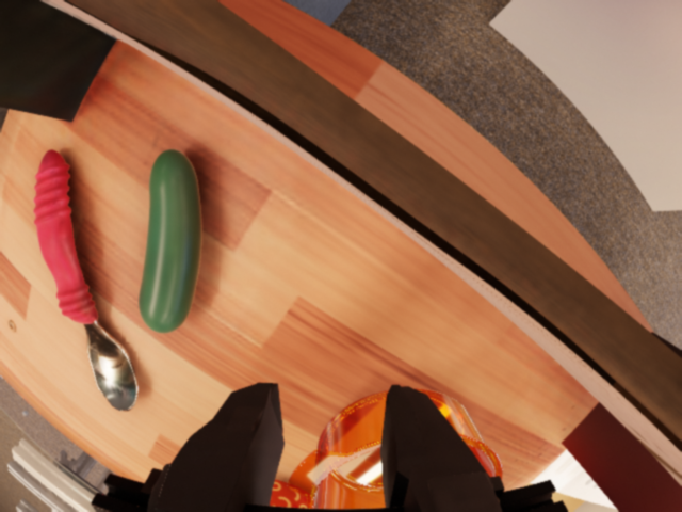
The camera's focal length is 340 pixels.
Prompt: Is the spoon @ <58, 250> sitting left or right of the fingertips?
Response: Left, no doubt.

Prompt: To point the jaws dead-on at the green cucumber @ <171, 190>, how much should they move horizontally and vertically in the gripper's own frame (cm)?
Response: Move the gripper 5.4 centimetres left and 6.1 centimetres up.

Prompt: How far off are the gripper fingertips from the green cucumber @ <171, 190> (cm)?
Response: Estimated at 8.7 centimetres.

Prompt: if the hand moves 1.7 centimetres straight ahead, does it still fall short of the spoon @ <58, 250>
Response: Yes.

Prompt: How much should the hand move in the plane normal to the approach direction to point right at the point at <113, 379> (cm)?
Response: The in-plane displacement from the gripper axis to the point at <113, 379> amounts to 11.5 centimetres left and 3.3 centimetres down.

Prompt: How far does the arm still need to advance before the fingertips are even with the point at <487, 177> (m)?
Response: Roughly 0.051 metres ahead of the tips.

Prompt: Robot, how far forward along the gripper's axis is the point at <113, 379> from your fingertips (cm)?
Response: Something like 4.5 centimetres.

